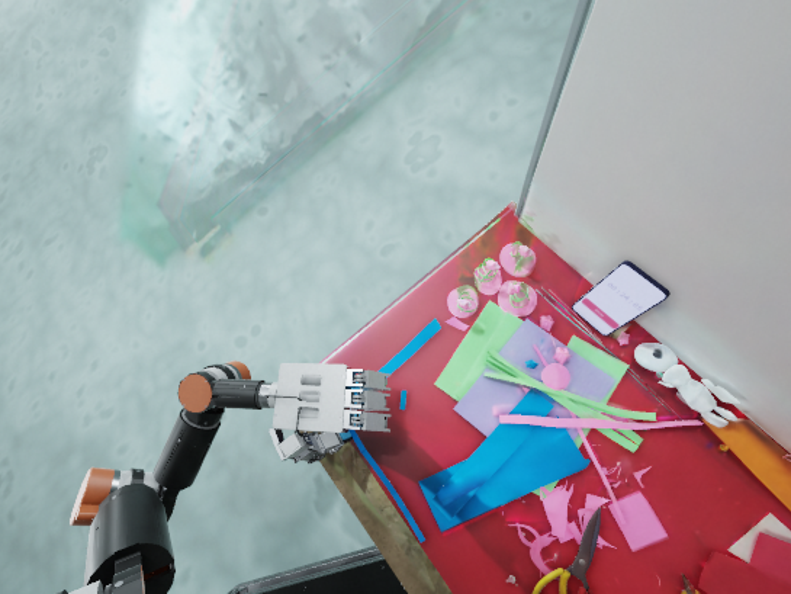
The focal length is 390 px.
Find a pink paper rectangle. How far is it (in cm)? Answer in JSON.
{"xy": [643, 536], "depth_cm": 59.2}
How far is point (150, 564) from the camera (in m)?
0.532
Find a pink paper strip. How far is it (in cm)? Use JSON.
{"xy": [566, 423], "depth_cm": 64.5}
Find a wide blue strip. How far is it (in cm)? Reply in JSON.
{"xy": [469, 481], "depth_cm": 66.4}
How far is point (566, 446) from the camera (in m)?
0.642
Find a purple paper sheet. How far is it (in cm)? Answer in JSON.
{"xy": [523, 347], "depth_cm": 69.9}
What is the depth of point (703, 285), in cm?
47.8
